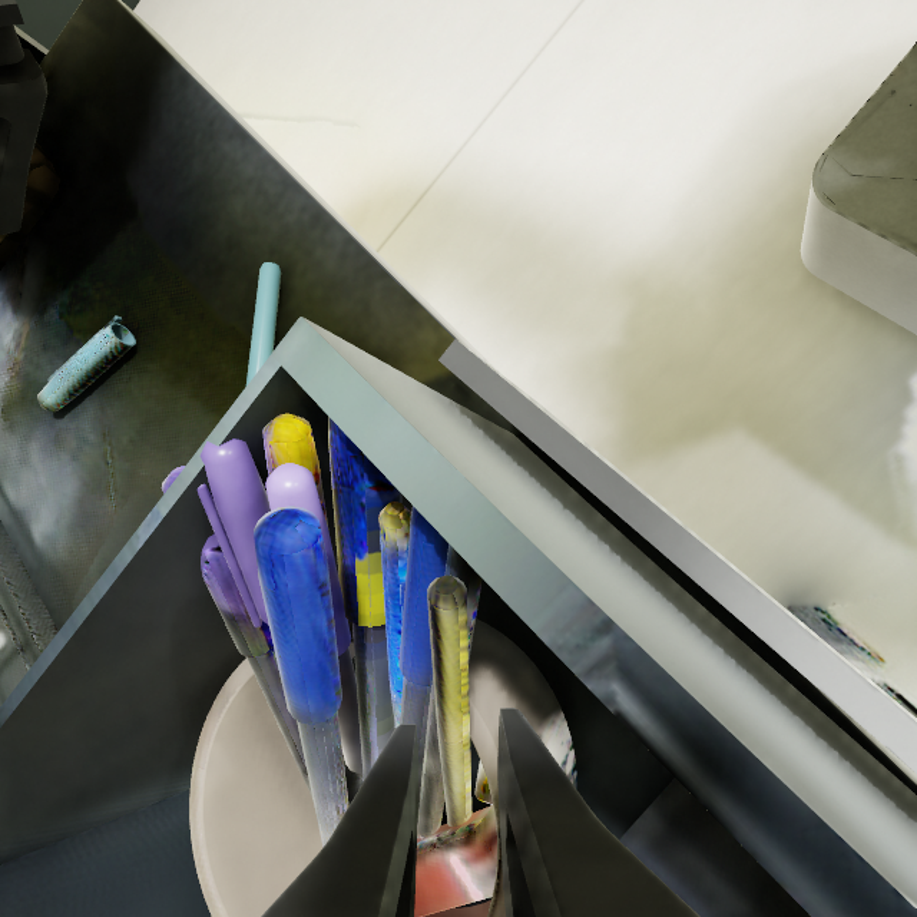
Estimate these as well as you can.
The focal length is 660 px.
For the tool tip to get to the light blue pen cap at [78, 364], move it 15.1 cm left, 2.0 cm up and 18.2 cm forward.
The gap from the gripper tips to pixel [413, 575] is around 2.8 cm.
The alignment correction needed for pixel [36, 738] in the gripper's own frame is 8.3 cm left and 1.7 cm down.
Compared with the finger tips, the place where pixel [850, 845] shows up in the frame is lower.
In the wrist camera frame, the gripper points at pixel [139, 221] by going up.
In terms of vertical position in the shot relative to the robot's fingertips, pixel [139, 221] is further up.
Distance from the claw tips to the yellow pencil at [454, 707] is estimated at 1.0 cm.
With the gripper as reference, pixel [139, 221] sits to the left.
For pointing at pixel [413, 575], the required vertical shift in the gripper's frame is up.
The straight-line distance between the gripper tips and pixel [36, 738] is 8.7 cm.
